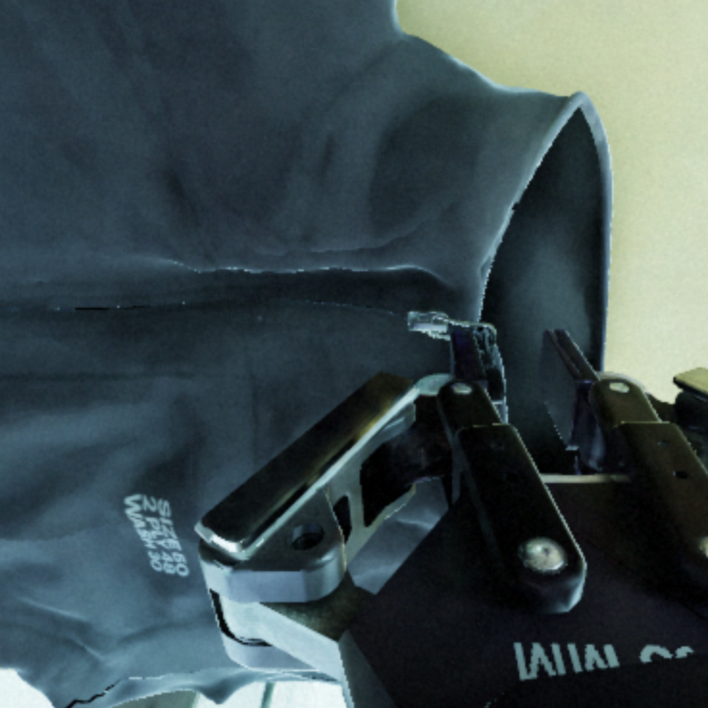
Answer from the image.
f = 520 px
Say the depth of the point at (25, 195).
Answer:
20.4 cm.
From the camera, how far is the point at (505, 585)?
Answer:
7.1 cm.
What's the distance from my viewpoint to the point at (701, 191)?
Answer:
18.9 cm.
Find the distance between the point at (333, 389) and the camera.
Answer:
20.6 cm.
